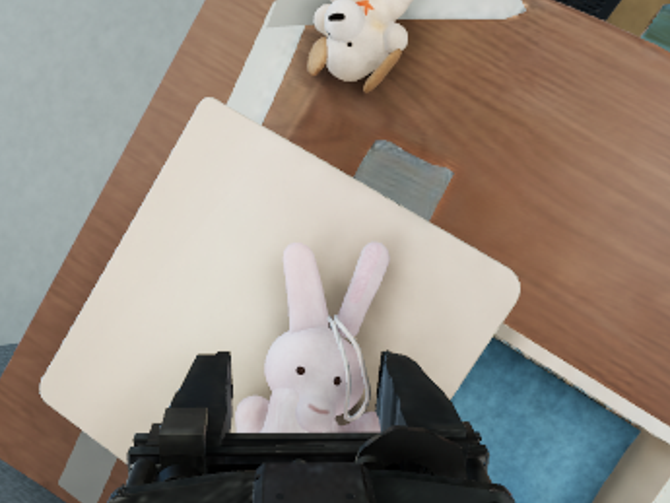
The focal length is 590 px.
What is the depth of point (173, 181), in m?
0.249
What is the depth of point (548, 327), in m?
0.318
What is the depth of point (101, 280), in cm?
25.4
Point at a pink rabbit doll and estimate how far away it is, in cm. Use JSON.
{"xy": [331, 366], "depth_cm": 21.1}
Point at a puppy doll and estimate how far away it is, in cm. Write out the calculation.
Location: (362, 35)
Endpoints: (315, 19), (407, 35)
Size in pixels = √((407 − 315)² + (35 − 19)²) = 93 px
Physical size ≈ 5.1 cm
Distance from the camera = focal length × physical size ÷ size in pixels = 590 × 5.1 ÷ 93 = 32.4 cm
